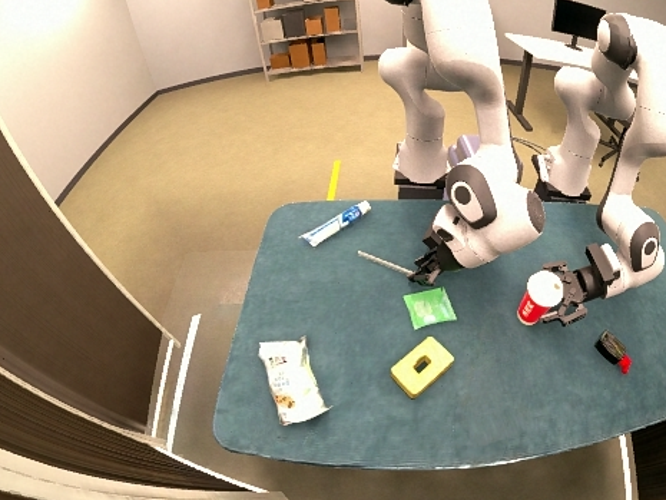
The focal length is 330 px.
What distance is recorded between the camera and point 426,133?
834 mm

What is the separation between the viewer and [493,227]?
0.488 metres

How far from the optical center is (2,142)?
0.558 meters

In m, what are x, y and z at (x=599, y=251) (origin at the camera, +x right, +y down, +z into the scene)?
(0.532, 0.004, 0.509)

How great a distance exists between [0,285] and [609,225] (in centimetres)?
148.3

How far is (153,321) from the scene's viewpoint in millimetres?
1321

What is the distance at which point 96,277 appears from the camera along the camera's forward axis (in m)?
0.989

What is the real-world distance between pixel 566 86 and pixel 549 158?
0.297 metres

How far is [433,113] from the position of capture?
78.9cm

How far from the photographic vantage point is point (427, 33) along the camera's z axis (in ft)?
1.333

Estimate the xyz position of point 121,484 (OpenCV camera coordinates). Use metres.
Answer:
(-0.315, 0.345, 0.328)

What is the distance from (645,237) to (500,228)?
331mm

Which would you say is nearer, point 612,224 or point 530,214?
point 530,214

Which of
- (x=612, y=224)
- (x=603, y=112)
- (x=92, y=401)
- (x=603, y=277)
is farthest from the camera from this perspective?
(x=92, y=401)

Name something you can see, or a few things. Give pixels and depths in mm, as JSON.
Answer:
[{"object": "block", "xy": [407, 364], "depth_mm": 591}, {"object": "black bottle", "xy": [605, 345], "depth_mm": 526}, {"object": "green square packet", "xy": [418, 307], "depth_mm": 696}, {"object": "white snack bag", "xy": [282, 373], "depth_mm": 610}]

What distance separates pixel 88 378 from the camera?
0.848m

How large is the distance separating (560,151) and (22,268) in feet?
5.383

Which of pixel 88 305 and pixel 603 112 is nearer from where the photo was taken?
pixel 603 112
